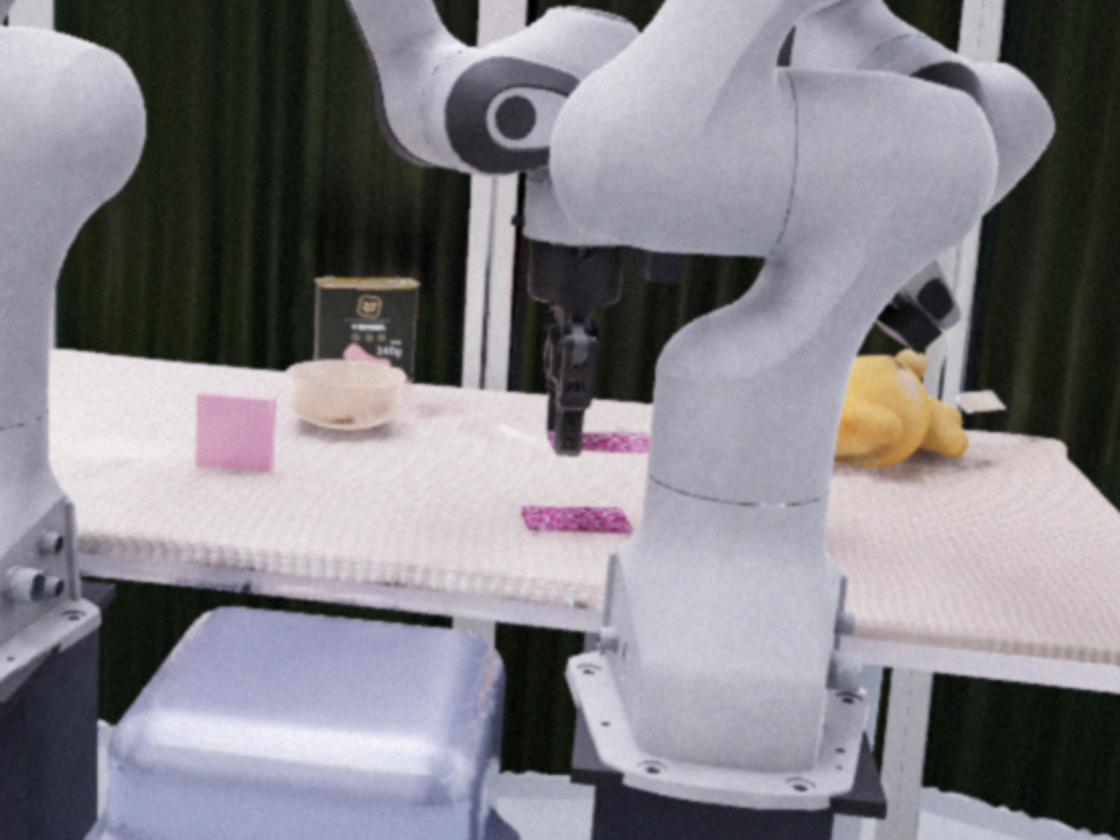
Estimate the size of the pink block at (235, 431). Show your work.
Real span ≈ 7.0 cm
Opposite edges: (196, 429), (273, 433)
Span in the image = sqrt((273 - 196)^2 + (433 - 429)^2) = 77 px
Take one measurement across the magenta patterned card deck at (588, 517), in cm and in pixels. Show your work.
Real span ≈ 8.8 cm
Opposite edges: (523, 516), (628, 519)
Span in the image = sqrt((628 - 523)^2 + (519 - 516)^2) = 105 px
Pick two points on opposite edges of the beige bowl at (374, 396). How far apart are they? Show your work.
Real span ≈ 10.7 cm
Opposite edges: (290, 396), (399, 396)
Span in the image = 399 - 290 = 109 px
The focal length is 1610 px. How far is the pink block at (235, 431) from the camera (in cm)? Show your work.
Depth = focal length * real span / span in the image = 1610 * 7.0 / 77 = 146.4 cm
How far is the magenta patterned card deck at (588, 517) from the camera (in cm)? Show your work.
Depth = focal length * real span / span in the image = 1610 * 8.8 / 105 = 134.9 cm
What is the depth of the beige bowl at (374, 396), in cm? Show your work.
Depth = focal length * real span / span in the image = 1610 * 10.7 / 109 = 158.0 cm
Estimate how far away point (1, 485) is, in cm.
101.5
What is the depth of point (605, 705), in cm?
96.8
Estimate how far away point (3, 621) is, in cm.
100.5
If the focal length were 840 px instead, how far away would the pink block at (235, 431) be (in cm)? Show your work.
Depth = focal length * real span / span in the image = 840 * 7.0 / 77 = 76.4 cm
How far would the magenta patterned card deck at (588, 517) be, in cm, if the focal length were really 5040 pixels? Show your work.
Depth = focal length * real span / span in the image = 5040 * 8.8 / 105 = 422.4 cm
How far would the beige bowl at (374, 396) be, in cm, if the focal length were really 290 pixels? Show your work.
Depth = focal length * real span / span in the image = 290 * 10.7 / 109 = 28.5 cm
